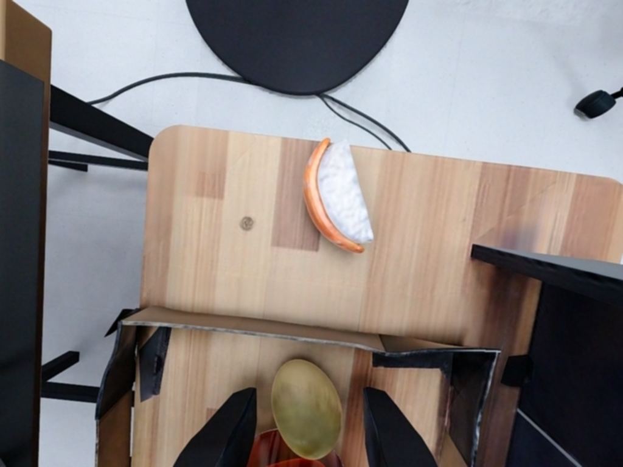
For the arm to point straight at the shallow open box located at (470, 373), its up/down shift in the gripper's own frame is 1 cm up.
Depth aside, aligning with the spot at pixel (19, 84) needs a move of 17 cm to the left and 18 cm up.
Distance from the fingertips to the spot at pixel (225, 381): 6 cm.
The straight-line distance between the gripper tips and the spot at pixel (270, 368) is 3 cm.
